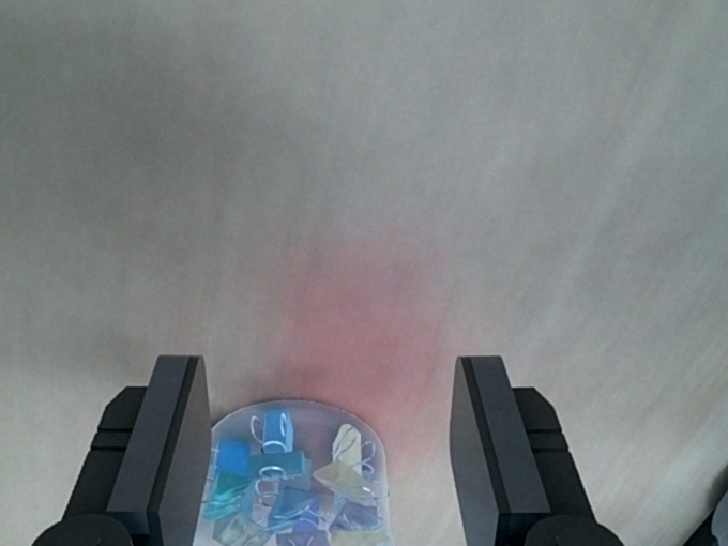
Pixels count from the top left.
If the hand keeps moving straight where it points, how far until the fingertips are level with the clear rounded tub at x=316, y=466, in cm? 17 centimetres.
Lateral offset direction of the surface at x=670, y=437 relative to the TCP: left or right? Right.
The surface at x=87, y=125 — how far ahead of the fingertips along the approach axis, in cm? 18 centimetres.
